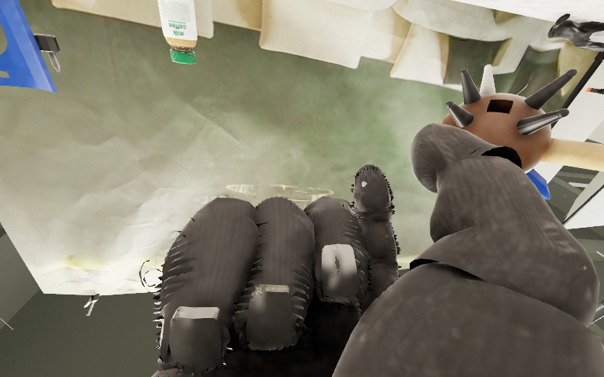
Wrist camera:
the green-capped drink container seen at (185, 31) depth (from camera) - 37.2 cm.
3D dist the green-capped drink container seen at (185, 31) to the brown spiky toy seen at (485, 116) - 43.9 cm.
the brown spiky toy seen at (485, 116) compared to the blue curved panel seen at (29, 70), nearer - The brown spiky toy.
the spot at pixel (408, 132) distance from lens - 90.0 cm.
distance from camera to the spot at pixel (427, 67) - 76.4 cm.
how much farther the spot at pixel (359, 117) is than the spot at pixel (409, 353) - 79.8 cm.
